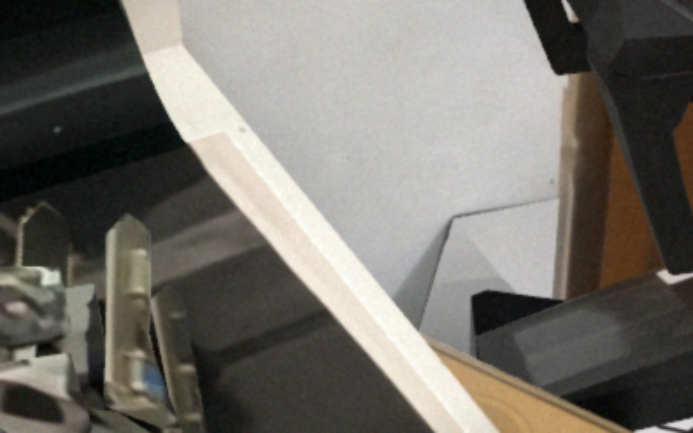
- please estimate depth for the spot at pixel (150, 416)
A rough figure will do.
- 53 centimeters.
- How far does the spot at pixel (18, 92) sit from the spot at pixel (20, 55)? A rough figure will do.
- 2 centimeters.
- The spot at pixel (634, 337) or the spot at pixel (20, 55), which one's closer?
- The spot at pixel (20, 55).
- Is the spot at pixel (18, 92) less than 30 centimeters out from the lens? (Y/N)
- N.
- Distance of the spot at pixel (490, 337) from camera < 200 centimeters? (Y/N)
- Y.
